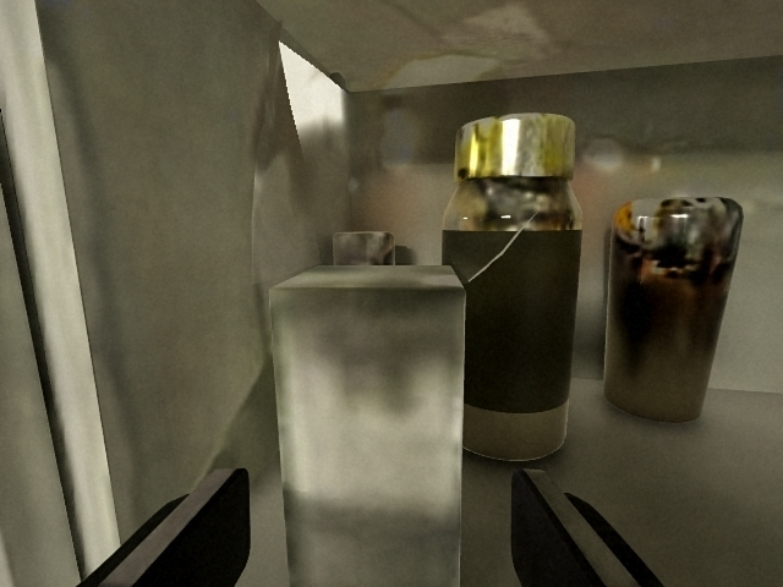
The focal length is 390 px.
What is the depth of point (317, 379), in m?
0.081
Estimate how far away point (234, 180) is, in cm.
17.9
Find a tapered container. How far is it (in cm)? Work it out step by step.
Pixel: (671, 308)
Edges: (647, 419), (681, 197)
Span in pixels = √((681 - 647)² + (419 - 197)²) = 225 px
True span ≈ 14.1 cm
Depth = focal length · true span / span in pixels = 390 · 14.1 / 225 = 24.4 cm
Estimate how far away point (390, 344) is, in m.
0.079
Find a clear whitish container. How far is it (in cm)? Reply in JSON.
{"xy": [356, 385], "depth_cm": 8.1}
